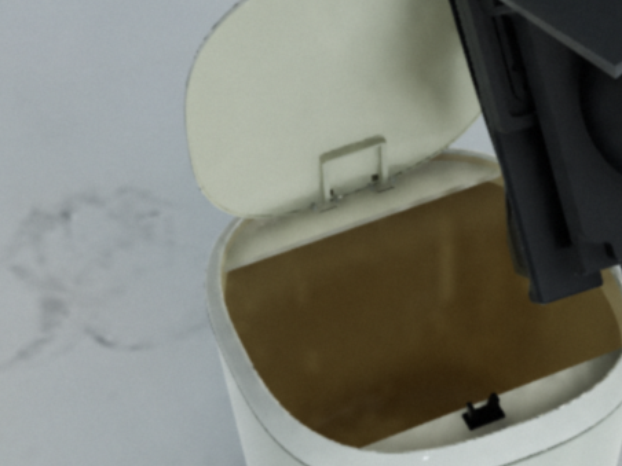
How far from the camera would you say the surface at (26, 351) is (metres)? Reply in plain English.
In this image, the depth of the surface at (26, 351) is roughly 0.731 metres.
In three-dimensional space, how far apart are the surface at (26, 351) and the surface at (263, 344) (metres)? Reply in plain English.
In the real scene, the surface at (26, 351) and the surface at (263, 344) are separated by 0.137 metres, point to point.
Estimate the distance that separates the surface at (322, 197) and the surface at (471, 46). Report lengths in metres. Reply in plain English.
The distance from the surface at (322, 197) to the surface at (471, 46) is 0.130 metres.
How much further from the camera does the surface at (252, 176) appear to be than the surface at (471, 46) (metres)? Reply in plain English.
From the viewpoint, the surface at (252, 176) is farther than the surface at (471, 46) by approximately 0.095 metres.
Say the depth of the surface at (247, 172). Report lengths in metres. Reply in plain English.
From where the picture was taken, the surface at (247, 172) is about 0.568 metres away.
